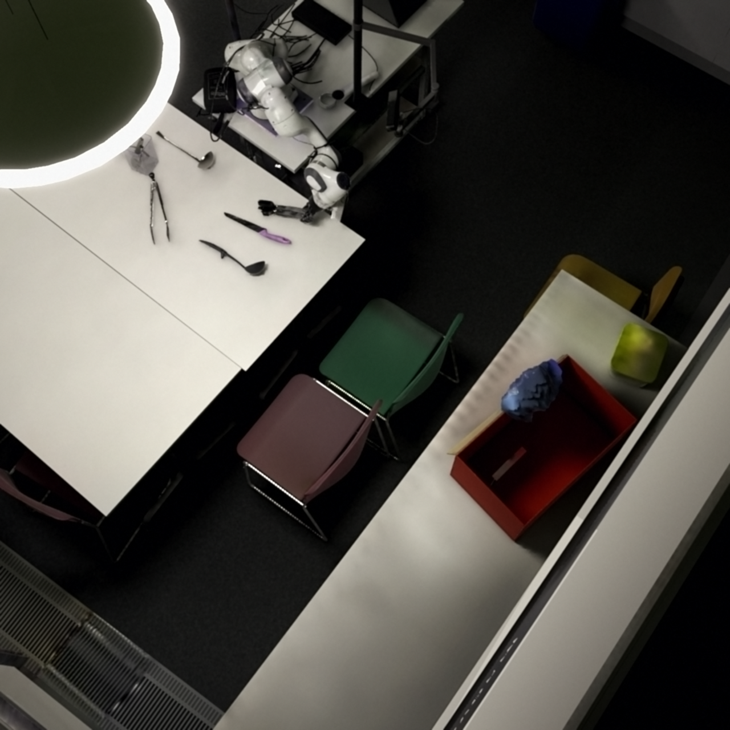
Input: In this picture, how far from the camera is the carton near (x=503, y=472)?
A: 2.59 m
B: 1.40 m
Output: A
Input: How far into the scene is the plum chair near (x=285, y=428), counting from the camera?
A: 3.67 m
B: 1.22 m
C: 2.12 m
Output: A
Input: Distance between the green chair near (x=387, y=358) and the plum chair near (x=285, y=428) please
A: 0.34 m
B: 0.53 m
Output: B
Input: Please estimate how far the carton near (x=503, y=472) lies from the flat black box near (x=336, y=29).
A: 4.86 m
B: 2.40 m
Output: B
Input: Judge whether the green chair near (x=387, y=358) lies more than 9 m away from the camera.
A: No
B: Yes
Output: A
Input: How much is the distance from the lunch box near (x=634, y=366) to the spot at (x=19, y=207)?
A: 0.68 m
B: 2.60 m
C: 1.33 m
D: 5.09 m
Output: B
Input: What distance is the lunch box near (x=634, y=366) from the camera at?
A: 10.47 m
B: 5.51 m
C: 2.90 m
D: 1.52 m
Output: C
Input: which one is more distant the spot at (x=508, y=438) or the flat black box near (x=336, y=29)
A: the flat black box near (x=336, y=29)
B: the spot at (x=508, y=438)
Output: A
